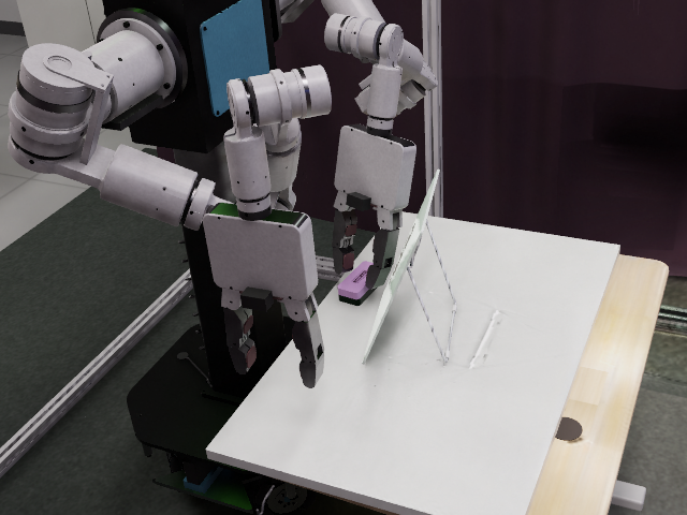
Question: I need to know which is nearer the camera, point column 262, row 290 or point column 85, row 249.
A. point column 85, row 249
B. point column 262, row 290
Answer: B. point column 262, row 290

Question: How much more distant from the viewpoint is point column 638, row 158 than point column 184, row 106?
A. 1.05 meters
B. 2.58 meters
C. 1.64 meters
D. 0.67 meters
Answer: A. 1.05 meters

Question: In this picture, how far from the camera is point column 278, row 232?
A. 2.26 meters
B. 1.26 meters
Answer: B. 1.26 meters

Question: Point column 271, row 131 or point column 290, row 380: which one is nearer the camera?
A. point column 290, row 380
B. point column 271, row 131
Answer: B. point column 271, row 131

